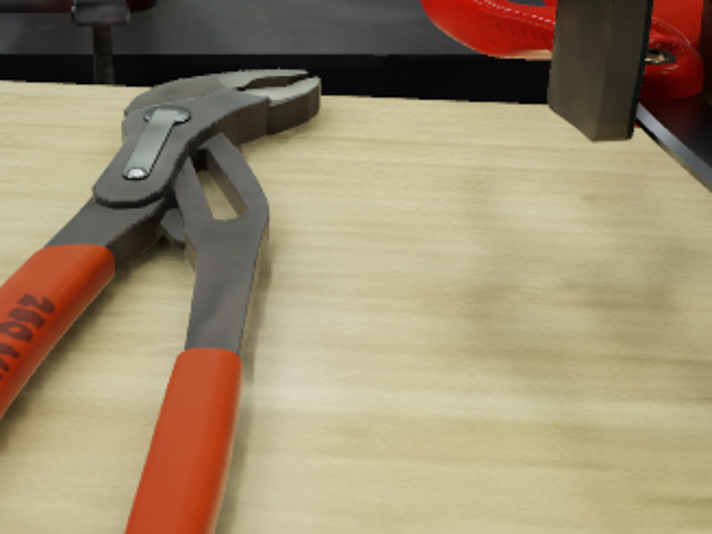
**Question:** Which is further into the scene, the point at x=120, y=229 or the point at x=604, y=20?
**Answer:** the point at x=120, y=229

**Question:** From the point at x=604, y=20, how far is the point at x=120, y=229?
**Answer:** 0.11 m

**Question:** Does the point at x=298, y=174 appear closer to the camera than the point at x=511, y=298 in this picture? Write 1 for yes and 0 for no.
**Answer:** 0

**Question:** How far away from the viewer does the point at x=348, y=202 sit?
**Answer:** 0.33 m

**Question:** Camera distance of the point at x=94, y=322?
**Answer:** 0.28 m

